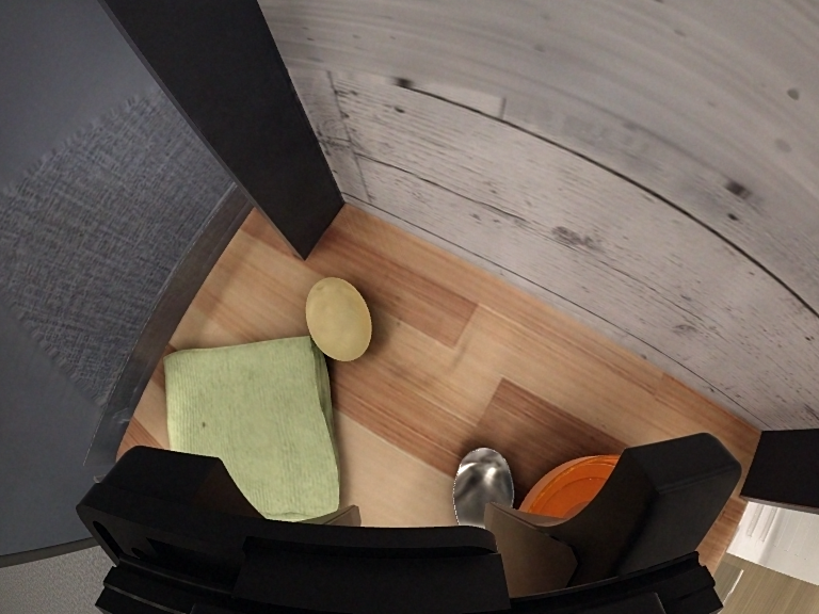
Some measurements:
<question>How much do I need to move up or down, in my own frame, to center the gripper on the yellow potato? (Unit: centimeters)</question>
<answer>up by 6.2 centimeters</answer>
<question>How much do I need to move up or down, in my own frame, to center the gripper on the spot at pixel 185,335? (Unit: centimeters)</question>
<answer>up by 3.9 centimeters</answer>
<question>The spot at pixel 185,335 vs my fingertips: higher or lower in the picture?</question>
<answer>higher</answer>
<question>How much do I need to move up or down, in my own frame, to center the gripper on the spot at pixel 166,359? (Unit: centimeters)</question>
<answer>up by 2.9 centimeters</answer>
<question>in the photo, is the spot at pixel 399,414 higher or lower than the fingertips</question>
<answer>higher</answer>
